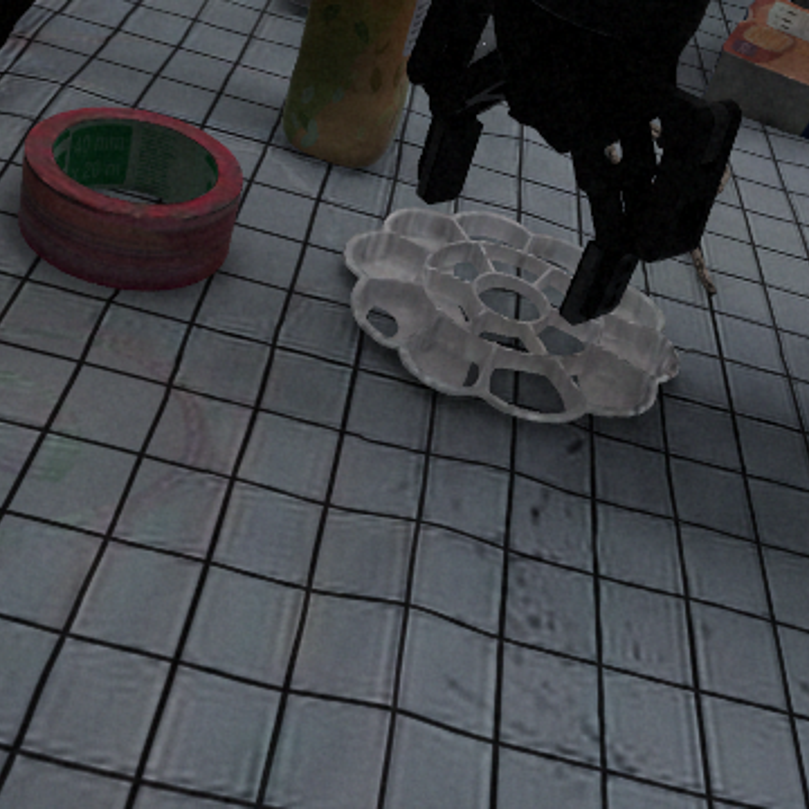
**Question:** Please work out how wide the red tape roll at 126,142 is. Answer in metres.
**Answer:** I'd estimate 0.099 m.

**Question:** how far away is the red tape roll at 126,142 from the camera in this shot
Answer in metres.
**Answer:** Roughly 0.627 m.

